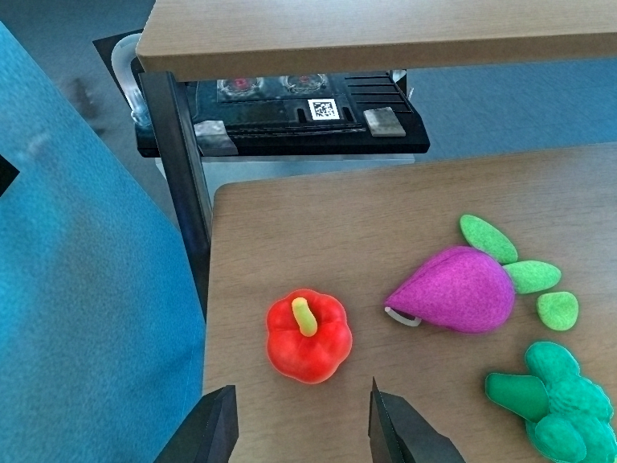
For this image, determine the depth of the green broccoli toy located at [566, 413]. (Unit: centimetres) Answer: 13.0 centimeters.
For this image, determine the depth of the purple plush turnip located at [449, 290]. (Unit: centimetres) Answer: 15.4 centimeters.
For this image, determine the depth of the red bell pepper toy located at [308, 314]. (Unit: centimetres) Answer: 11.6 centimeters.
For this image, determine the depth of pixel [475, 284]. (Unit: centimetres) Answer: 15.1 centimeters.
For this image, determine the depth of pixel [430, 183]. (Unit: centimetres) Answer: 25.0 centimeters.
For this image, determine the depth of pixel [396, 215]. (Unit: centimetres) Answer: 23.1 centimeters.
